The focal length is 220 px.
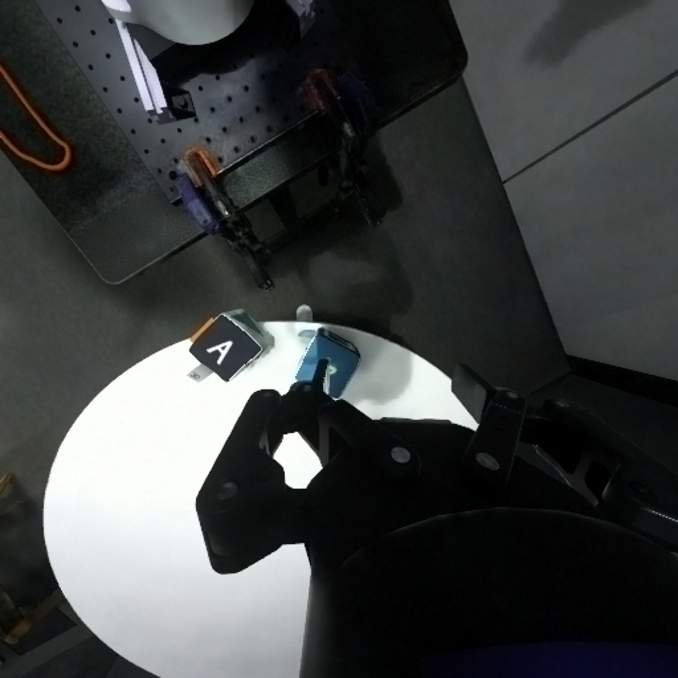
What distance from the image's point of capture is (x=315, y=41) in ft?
0.914

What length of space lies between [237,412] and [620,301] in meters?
1.425

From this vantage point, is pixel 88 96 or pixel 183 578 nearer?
pixel 88 96

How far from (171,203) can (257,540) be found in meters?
0.394

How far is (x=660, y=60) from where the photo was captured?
0.548 metres

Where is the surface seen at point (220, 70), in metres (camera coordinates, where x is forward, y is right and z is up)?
(0.277, -0.148, 0.335)

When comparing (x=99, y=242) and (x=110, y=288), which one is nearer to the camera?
(x=99, y=242)

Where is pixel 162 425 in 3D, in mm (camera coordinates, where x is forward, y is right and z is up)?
(418, -333, -163)

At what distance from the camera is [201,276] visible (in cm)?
106.5

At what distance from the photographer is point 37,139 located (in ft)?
0.942

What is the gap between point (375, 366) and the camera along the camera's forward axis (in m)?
0.423

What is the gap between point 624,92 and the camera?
61.9 centimetres

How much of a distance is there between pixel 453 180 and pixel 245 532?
4.596ft

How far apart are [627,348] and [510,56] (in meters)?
1.237

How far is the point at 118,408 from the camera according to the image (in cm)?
40.6

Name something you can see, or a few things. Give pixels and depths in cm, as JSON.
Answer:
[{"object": "block", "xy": [242, 340], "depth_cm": 31.9}]

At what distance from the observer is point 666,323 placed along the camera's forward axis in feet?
2.613

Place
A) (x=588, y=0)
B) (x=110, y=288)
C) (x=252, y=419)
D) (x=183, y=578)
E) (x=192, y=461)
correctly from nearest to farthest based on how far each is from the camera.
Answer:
(x=252, y=419)
(x=192, y=461)
(x=183, y=578)
(x=588, y=0)
(x=110, y=288)
